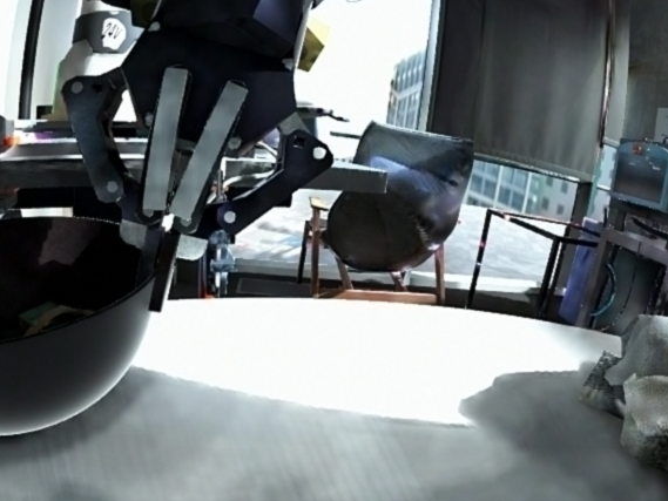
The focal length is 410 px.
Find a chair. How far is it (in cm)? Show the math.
Pixel: (398, 225)
Opposite edges: (309, 202), (451, 231)
Apparent size = sqrt((451 - 309)**2 + (231 - 202)**2) = 145 px
True size ~ 69.9 cm
Distance from the camera = focal length * true size / apparent size = 410 * 69.9 / 145 = 197.6 cm
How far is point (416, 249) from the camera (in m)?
1.952
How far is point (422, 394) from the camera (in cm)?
22.1
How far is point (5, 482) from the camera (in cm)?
11.2
